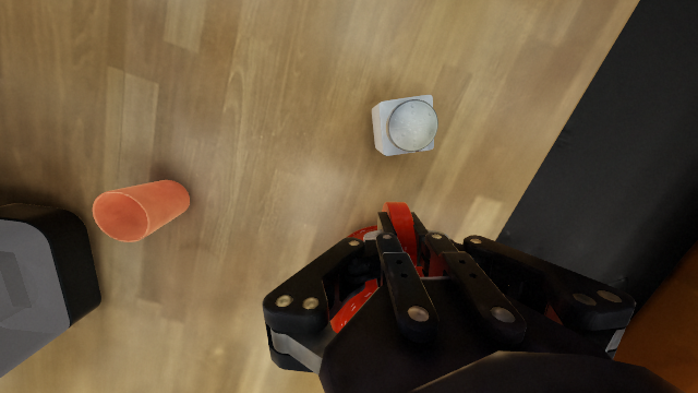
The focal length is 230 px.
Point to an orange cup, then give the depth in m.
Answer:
(134, 204), 0.196 m

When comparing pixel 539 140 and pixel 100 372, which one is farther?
pixel 100 372

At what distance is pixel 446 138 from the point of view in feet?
0.67

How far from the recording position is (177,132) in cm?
20.1

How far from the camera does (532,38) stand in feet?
0.59

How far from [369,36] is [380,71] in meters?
0.03

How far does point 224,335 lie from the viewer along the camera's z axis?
26.7 cm

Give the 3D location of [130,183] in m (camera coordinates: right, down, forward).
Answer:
(-0.204, -0.012, 0.214)

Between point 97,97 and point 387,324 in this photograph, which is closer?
point 387,324

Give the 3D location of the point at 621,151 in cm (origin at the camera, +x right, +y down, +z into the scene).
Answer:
(111.2, -18.5, 93.8)

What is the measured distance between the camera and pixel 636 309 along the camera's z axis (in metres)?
1.17

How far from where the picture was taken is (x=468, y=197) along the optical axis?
0.719 feet

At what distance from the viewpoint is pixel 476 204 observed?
221 mm

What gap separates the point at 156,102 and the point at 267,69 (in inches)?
3.91

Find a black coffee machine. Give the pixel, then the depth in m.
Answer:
(65, 234), 0.207 m

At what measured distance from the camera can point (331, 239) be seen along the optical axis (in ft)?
0.76

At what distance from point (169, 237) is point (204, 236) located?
0.04 meters

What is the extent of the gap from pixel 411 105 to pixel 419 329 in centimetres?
11.4

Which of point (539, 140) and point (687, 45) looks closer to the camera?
point (539, 140)

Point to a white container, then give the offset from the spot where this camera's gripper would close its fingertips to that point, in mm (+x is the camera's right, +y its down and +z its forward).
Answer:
[413,129], offset (4, -61, -36)
